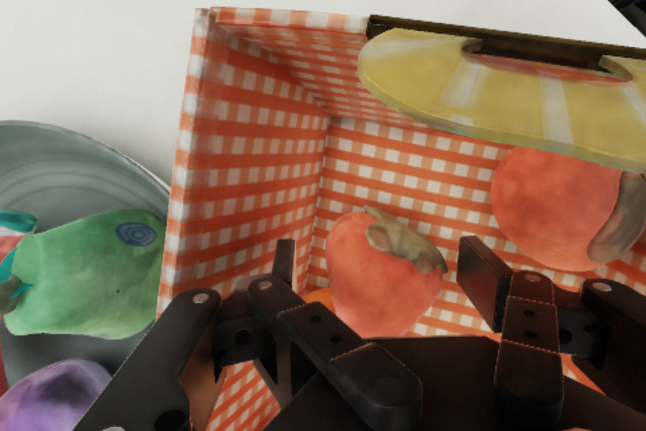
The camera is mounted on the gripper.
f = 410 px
- How far must the arm move sideways so the gripper is aligned with the surface at x=411, y=334 in cm? Write numbers in words.
- Right by two centimetres.
- Looking at this frame, how far are the fingertips from the surface at x=316, y=113 in cm? Write numbers in words.
- Seven centimetres.
- How much up-down offset separates the surface at x=411, y=334 from the TCP's approach line in the tool frame in cm? Write numbers in words.
- Down by five centimetres.
- Would moving the gripper 4 centimetres in its pointing direction leave it still before the surface at x=411, y=334? Answer yes or no.
- No.
